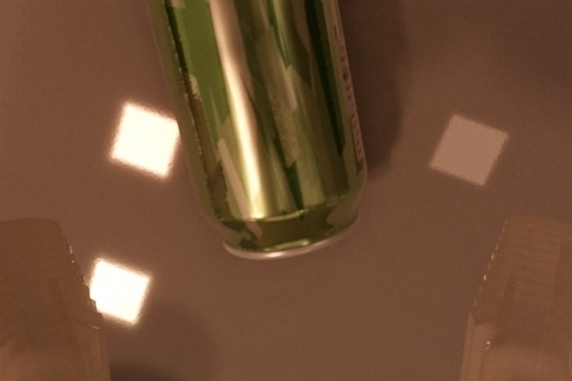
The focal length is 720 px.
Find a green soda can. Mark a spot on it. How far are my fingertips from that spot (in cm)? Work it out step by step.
Where the fingertips would meet: pixel (281, 237), depth ≈ 19.1 cm
Green soda can: pixel (299, 105), depth ≈ 23.4 cm
Forward = object depth − fingertip depth = 23.4 − 19.1 = 4.3 cm
Right of the fingertips ≈ 0.6 cm
Down from the fingertips ≈ -4.1 cm
Distance = √(forward² + right² + down²) = √(4.3² + 0.6² + (-4.1)²) = 6.0 cm
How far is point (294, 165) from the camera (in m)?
0.239
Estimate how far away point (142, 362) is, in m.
0.350
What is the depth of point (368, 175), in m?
0.303
